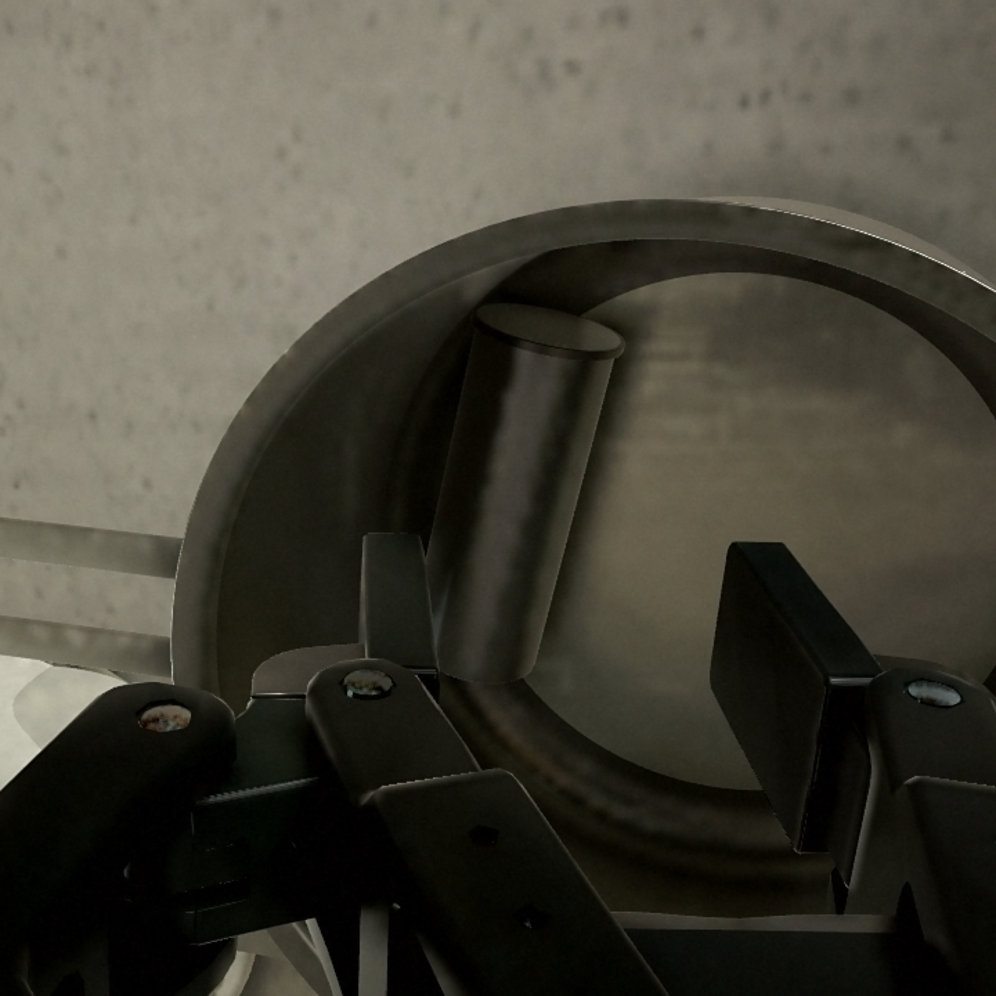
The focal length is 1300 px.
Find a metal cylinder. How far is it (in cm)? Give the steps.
Location: (512, 465)
Edges: (460, 679), (553, 308)
Apparent size = sqrt((553 - 460)^2 + (679 - 308)^2) = 382 px
True size: about 8.6 cm
Distance = focal length * true size / apparent size = 1300 * 8.6 / 382 = 29.3 cm
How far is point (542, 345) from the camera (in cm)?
26.6
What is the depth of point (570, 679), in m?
0.322
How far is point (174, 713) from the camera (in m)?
0.117
